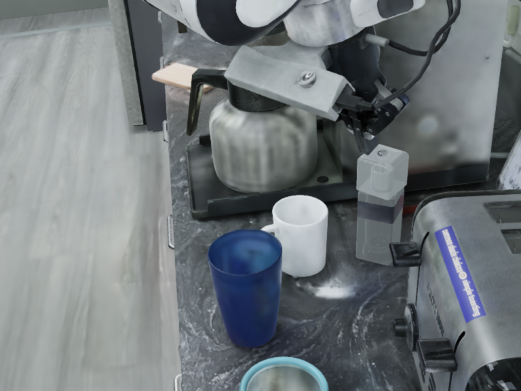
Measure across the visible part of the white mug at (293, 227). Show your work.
Physical size ≈ 10.5 cm
Edges: (291, 275), (295, 195)
Size in pixels = sqrt((295 - 291)^2 + (275 - 195)^2) = 80 px
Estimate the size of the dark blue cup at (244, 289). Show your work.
Physical size ≈ 13.7 cm
Edges: (244, 228), (244, 347)
Size in pixels = 347 - 228 = 119 px
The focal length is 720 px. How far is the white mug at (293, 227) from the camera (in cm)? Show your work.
Distance = focal length * physical size / size in pixels = 720 * 10.5 / 80 = 94.5 cm
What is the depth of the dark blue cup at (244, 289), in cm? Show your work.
Distance = focal length * physical size / size in pixels = 720 * 13.7 / 119 = 82.9 cm
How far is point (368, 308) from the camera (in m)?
0.878
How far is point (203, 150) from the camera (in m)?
1.230
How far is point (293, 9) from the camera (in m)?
0.595
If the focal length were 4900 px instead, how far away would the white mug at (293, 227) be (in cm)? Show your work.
Distance = focal length * physical size / size in pixels = 4900 * 10.5 / 80 = 643.1 cm
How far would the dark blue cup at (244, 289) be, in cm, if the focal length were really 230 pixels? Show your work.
Distance = focal length * physical size / size in pixels = 230 * 13.7 / 119 = 26.5 cm
